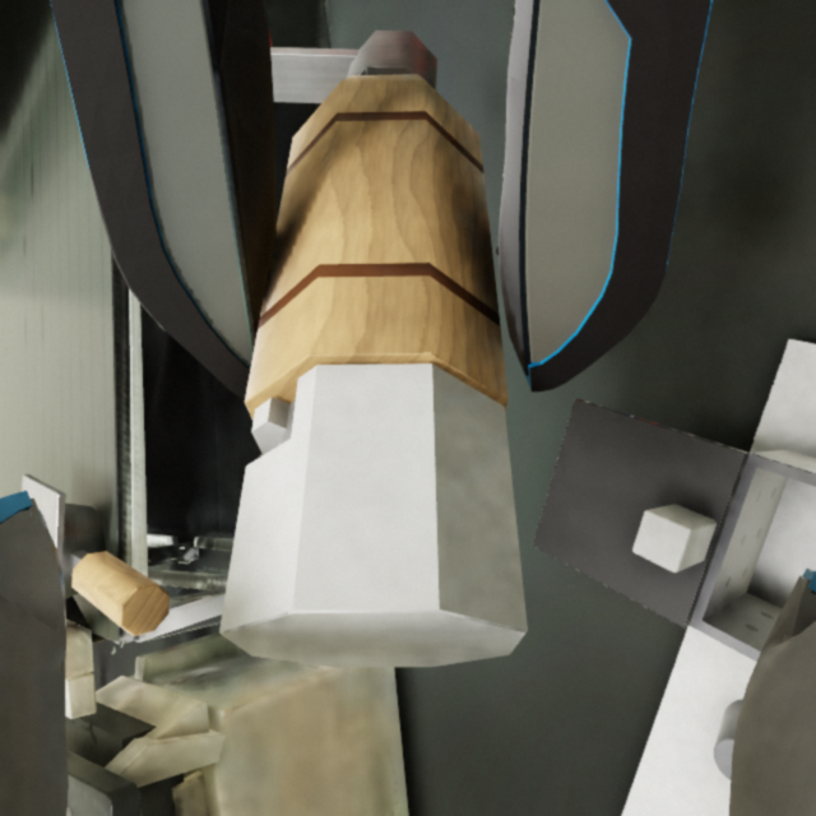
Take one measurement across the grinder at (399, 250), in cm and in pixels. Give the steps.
Real span ≈ 4.3 cm
Edge pixels: (269, 265), (490, 241)
Span in the image = √((490 − 269)² + (265 − 241)²) = 222 px
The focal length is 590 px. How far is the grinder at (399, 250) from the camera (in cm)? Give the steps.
Distance from the camera = focal length × real span / span in the image = 590 × 4.3 / 222 = 11.4 cm
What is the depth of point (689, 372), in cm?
24.2
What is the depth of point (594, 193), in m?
0.09
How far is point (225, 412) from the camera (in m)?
0.52
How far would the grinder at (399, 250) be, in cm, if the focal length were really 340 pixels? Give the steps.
Distance from the camera = focal length × real span / span in the image = 340 × 4.3 / 222 = 6.6 cm
